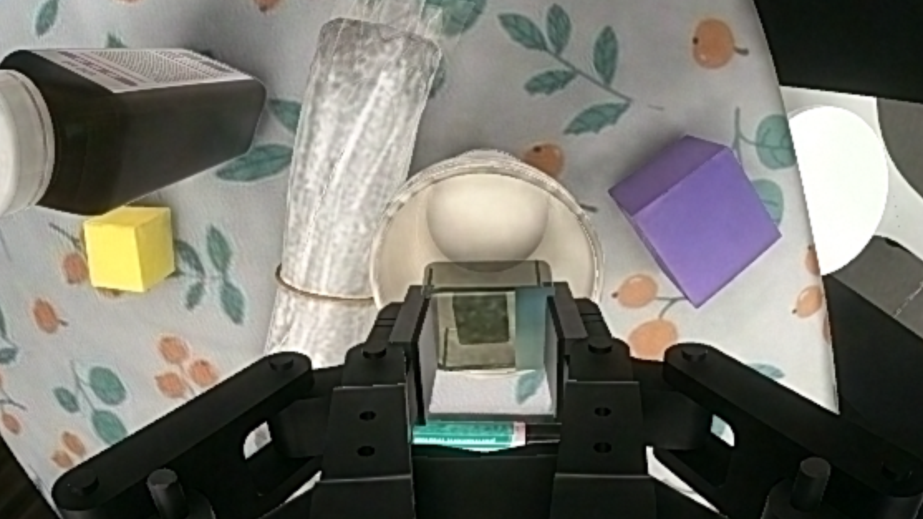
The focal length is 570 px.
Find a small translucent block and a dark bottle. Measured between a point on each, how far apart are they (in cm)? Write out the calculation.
Small translucent block: at (478, 320), depth ~ 14.4 cm
Dark bottle: at (143, 105), depth ~ 15.1 cm
Gap across the image ~ 11.9 cm
Depth gap = 15.1 - 14.4 = 0.7 cm
Straight-line distance = sqrt(gap across the image**2 + depth gap**2) = sqrt(11.9**2 + 0.7**2) = 11.9 cm
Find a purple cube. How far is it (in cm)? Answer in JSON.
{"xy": [691, 214], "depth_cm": 22.3}
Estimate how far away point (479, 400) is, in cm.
29.7
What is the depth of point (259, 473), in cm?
9.7
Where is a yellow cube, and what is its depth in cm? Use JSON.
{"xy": [131, 252], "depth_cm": 24.1}
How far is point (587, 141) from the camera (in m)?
0.267
